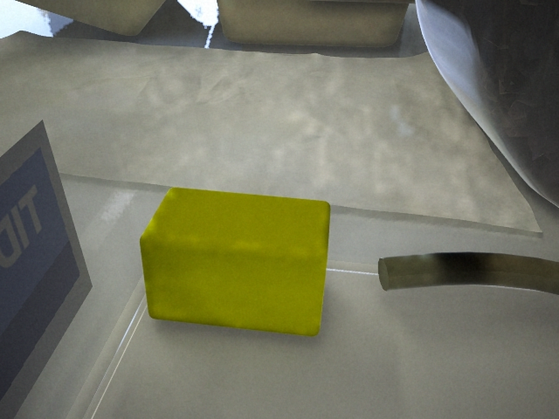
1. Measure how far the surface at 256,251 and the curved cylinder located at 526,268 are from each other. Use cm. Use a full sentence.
Measured in 3D, the distance from the surface at 256,251 to the curved cylinder located at 526,268 is 7.2 centimetres.
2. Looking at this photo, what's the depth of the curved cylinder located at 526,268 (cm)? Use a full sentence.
From the lens, the curved cylinder located at 526,268 is about 13.9 centimetres away.
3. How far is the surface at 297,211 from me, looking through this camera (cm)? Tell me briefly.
The surface at 297,211 sits 13.5 centimetres from the camera.
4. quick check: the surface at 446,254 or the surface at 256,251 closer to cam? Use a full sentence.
Comparing how far the surface at 446,254 and the surface at 256,251 are from the camera, the nearer is the surface at 256,251.
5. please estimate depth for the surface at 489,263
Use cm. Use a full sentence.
Seen from the camera, the surface at 489,263 lies at a depth of 14.0 centimetres.
